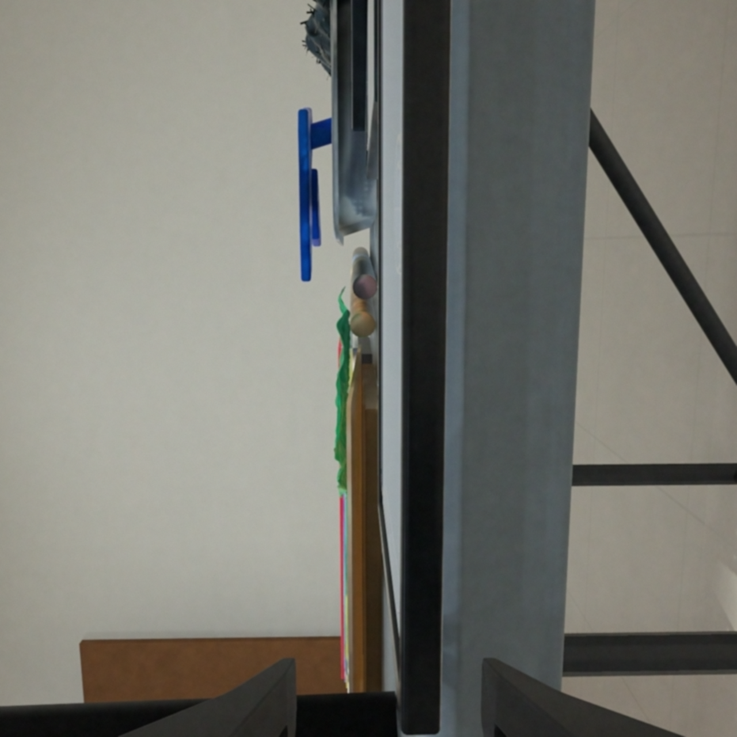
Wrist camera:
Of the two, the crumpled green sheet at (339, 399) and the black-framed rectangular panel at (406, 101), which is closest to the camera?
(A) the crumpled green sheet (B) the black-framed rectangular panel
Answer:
B
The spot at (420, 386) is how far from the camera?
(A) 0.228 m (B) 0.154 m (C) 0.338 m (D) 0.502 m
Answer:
B
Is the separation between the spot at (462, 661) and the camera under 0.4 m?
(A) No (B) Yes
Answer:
B
